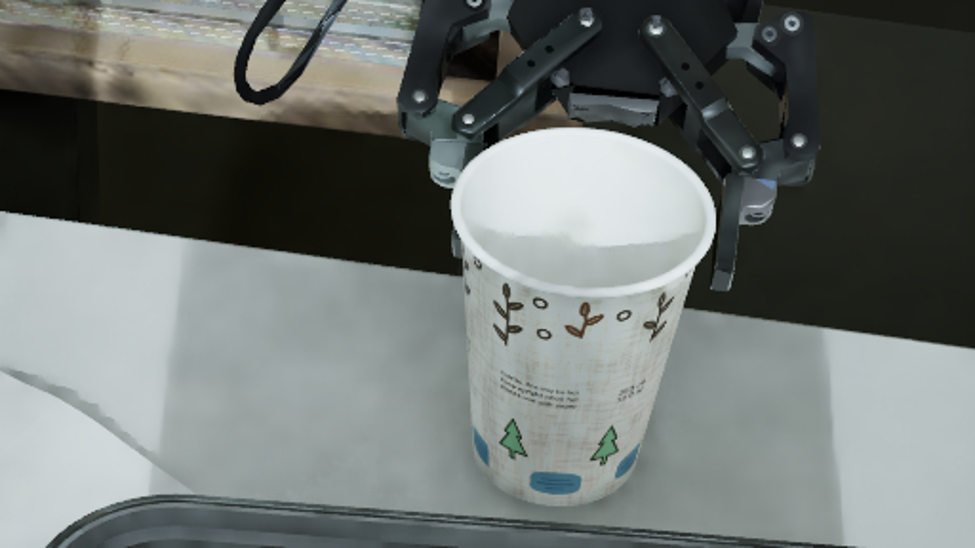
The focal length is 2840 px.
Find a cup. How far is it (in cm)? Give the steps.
Position in the image: (549, 267)
Edges: (575, 127), (609, 494)
Apparent span = √((609 − 575)² + (494 − 127)²) = 369 px
Real span ≈ 13.1 cm
Distance from the camera = focal length × real span ÷ apparent span = 2840 × 13.1 ÷ 369 = 100.8 cm
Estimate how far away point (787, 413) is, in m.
1.047
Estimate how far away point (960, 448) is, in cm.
104.0
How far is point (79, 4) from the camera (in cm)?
138.2
